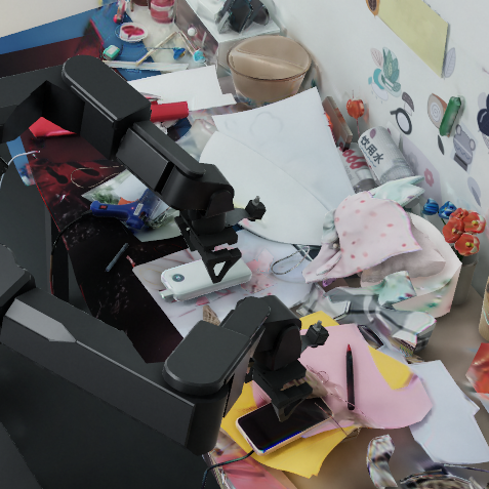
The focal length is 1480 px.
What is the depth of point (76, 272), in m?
2.709
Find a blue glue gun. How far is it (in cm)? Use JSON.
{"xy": [140, 205], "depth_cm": 271.4}
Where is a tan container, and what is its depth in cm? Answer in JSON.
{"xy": [254, 74], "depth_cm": 312.8}
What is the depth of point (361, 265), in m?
2.538
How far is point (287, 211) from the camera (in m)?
2.750
